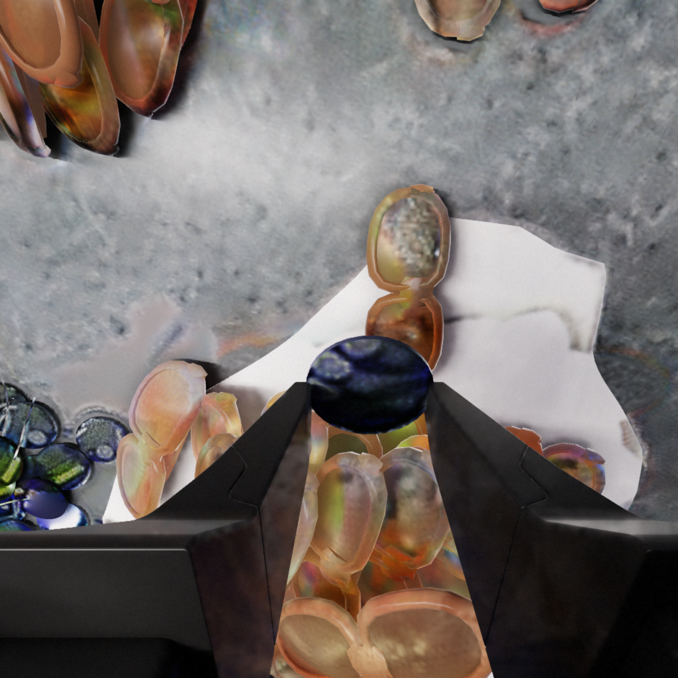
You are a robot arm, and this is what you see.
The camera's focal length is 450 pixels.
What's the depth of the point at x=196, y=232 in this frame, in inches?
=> Roughly 9.3 inches
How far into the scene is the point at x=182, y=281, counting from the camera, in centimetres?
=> Roughly 24.6 centimetres
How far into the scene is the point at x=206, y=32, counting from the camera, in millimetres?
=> Roughly 207 millimetres
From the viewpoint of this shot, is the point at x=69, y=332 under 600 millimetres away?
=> Yes
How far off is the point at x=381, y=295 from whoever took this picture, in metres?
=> Roughly 0.247 metres
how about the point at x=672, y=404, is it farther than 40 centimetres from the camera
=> No
